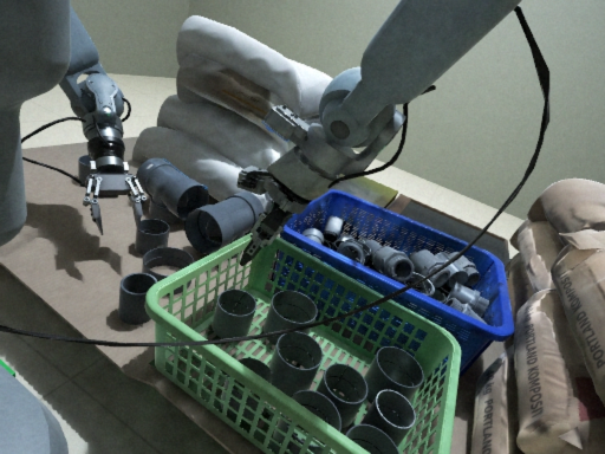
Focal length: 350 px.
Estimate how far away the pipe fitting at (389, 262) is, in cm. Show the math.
Actual span ≈ 10.1 cm
Endpoints: (373, 256), (413, 271)
Span in pixels = sqrt((413 - 373)^2 + (271 - 256)^2) = 43 px
Depth = focal length * actual span / span in pixels = 350 * 10.1 / 43 = 82.2 cm
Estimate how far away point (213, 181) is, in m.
1.056
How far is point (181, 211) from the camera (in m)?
0.953
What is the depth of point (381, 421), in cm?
52.4
